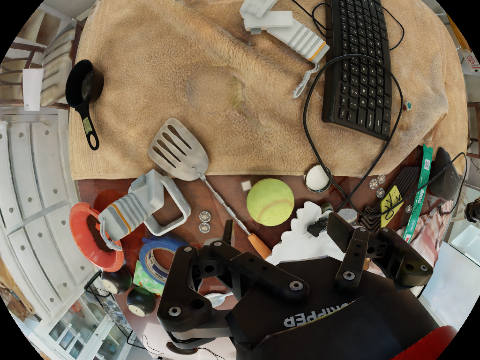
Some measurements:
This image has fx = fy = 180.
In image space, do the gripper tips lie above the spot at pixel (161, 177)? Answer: No.
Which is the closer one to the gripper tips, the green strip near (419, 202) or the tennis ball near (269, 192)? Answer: Nearer: the tennis ball
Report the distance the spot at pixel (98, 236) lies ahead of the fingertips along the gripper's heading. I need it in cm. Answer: 9.4 cm.
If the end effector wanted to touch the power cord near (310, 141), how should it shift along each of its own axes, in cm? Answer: The power cord near (310, 141) is 5.8 cm right, 7.2 cm up and 9.1 cm forward.
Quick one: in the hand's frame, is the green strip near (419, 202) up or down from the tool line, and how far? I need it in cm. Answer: The up/down offset of the green strip near (419, 202) from the tool axis, in the end effector's frame, is 2.6 cm down.
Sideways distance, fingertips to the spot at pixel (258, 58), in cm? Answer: Just about 1.5 cm left.
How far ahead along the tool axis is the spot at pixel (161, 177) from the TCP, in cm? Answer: Approximately 9.1 cm.
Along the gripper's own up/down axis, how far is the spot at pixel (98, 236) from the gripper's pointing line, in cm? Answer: Moving 10.6 cm down aligns it.
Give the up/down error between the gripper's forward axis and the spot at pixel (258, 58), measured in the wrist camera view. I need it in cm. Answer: Shift 18.4 cm up to line up.
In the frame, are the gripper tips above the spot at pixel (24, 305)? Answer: Yes.
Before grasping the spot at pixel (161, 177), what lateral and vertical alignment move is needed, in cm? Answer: 15.6 cm left and 1.9 cm up to line up with the spot at pixel (161, 177).
